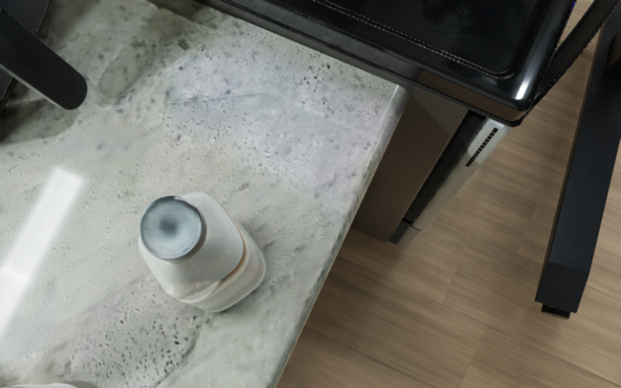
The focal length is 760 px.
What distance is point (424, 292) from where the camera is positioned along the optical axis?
4.907 feet

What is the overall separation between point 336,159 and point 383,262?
2.864ft

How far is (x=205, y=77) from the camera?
0.678 meters

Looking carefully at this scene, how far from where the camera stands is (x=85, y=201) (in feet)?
2.160

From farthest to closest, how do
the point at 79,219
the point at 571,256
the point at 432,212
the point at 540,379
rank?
the point at 540,379 → the point at 571,256 → the point at 432,212 → the point at 79,219

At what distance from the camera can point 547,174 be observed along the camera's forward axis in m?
1.536

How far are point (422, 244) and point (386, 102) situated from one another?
0.878 metres

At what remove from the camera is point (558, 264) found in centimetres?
136.2

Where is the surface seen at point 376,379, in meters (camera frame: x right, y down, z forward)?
(0.127, 0.357, 1.466)

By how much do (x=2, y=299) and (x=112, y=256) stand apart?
99 millimetres

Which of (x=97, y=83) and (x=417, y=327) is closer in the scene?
(x=97, y=83)

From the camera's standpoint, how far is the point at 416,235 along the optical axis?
129.6cm

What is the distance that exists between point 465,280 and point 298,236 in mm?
916

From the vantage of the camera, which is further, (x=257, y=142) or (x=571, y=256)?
(x=571, y=256)

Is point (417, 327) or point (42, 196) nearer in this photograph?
point (42, 196)

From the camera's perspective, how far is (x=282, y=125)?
668 mm

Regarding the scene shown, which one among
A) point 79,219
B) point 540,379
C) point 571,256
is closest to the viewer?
point 79,219

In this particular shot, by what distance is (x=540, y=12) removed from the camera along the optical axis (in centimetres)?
62.4

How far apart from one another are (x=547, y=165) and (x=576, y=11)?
13.45 inches

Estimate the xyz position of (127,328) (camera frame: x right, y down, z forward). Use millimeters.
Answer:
(-153, 112, 637)

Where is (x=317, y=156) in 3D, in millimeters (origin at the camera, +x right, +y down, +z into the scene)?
(6, -33, 662)

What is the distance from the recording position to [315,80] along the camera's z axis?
67.5 centimetres

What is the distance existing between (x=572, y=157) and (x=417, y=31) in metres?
0.872
